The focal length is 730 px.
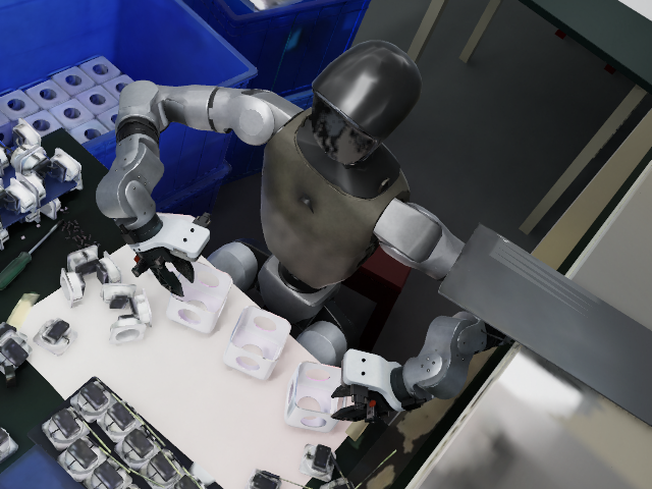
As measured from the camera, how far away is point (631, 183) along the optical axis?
1.752 m

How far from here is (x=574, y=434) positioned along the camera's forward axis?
0.765 m

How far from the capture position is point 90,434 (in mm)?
1028

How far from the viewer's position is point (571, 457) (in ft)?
2.452

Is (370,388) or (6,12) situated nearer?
(370,388)

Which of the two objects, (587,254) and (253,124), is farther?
(253,124)

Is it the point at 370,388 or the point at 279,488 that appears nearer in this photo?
the point at 370,388

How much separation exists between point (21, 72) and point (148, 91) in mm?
898

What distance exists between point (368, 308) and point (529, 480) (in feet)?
4.998

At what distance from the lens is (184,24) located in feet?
5.769

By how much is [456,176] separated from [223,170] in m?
1.099

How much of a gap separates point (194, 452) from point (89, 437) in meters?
0.149

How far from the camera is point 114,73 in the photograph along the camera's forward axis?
191.7 centimetres

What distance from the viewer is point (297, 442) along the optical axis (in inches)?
43.84

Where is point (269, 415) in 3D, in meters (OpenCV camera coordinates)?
(-0.088, 0.265, 1.127)

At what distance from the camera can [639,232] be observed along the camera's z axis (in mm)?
993

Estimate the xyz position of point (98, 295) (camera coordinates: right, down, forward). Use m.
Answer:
(-0.364, 0.082, 1.162)

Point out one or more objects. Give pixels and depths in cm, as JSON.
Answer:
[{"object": "square block", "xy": [103, 74], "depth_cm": 190.3}, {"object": "long grey panel", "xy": [591, 322], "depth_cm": 86.2}, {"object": "white housing", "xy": [173, 311], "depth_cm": 113.8}, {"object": "white grey component", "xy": [72, 463], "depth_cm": 98.0}]
